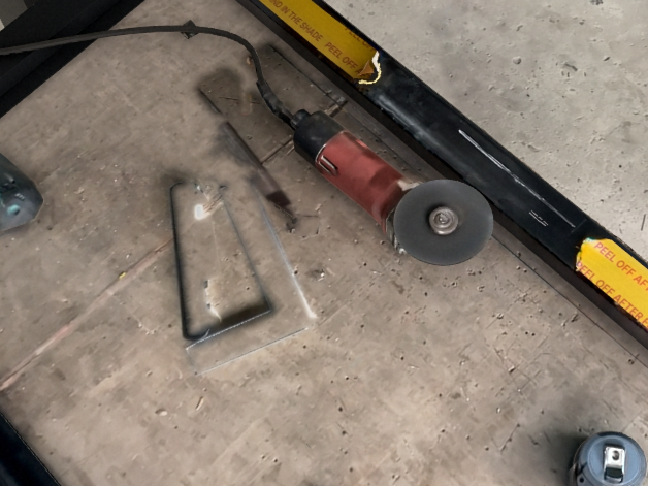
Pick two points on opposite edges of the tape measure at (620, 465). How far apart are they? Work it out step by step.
Actual size ~ 6.9 cm
Endpoints: (572, 464), (647, 466)
Size in pixels = sqrt((647 - 572)**2 + (466 - 464)**2) = 75 px
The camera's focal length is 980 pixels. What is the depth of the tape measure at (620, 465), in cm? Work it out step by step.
Depth = focal length * actual size / size in pixels = 980 * 6.9 / 75 = 90.2 cm
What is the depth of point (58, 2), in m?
1.218
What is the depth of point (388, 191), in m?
1.045
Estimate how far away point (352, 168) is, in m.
1.063
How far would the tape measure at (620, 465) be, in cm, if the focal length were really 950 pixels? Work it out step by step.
Depth = focal length * actual size / size in pixels = 950 * 6.9 / 75 = 87.4 cm
